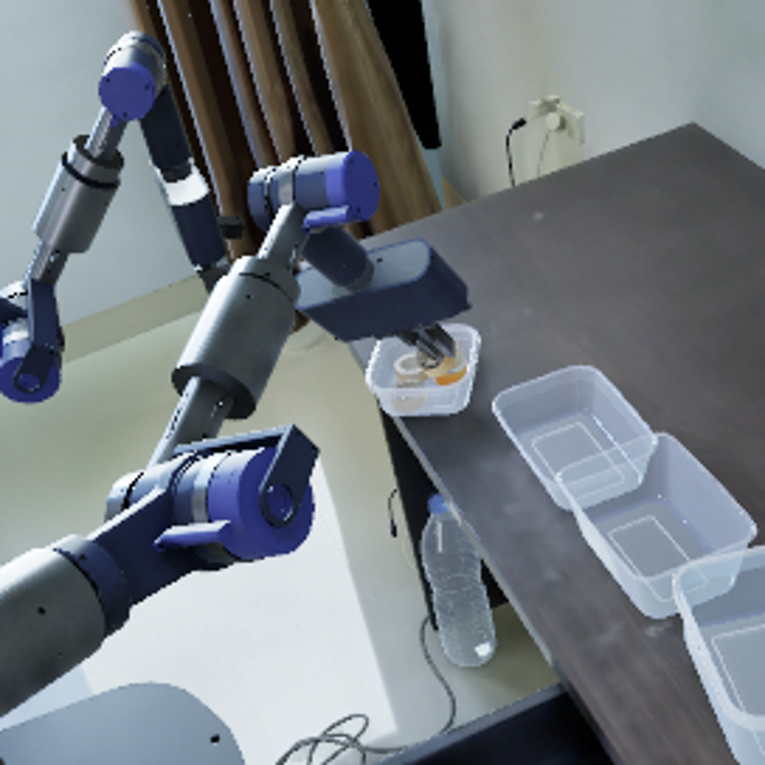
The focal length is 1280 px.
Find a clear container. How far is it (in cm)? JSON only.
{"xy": [693, 521], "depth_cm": 121.1}
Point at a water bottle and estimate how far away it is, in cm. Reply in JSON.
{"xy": [473, 645], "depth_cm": 204.8}
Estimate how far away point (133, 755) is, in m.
1.565
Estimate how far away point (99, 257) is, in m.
2.957
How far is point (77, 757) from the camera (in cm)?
157.9
